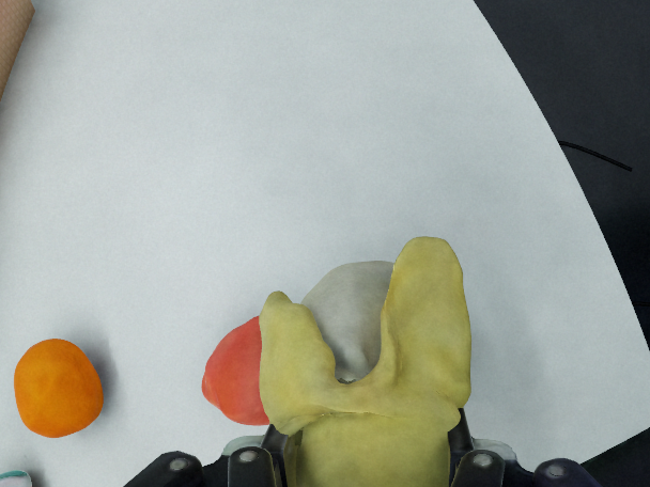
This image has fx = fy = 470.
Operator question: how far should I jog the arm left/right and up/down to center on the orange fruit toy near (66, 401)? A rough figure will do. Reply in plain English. 7 inches left and 1 inch down.
